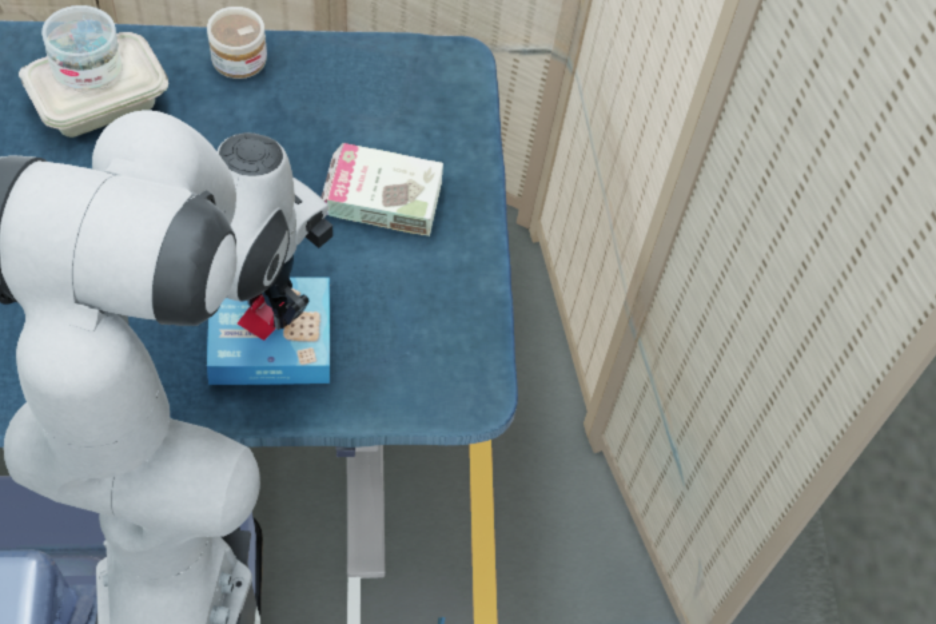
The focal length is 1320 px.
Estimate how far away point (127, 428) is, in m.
1.136
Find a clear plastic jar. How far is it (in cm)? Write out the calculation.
Location: (71, 75)
Endpoints: (52, 72), (122, 63)
Size in the image = √((122 - 52)² + (72 - 63)²) = 71 px
Physical size ≈ 9.6 cm
Distance = focal length × physical size / size in the image = 1320 × 9.6 / 71 = 178.5 cm
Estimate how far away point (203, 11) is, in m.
2.647
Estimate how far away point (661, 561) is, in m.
2.447
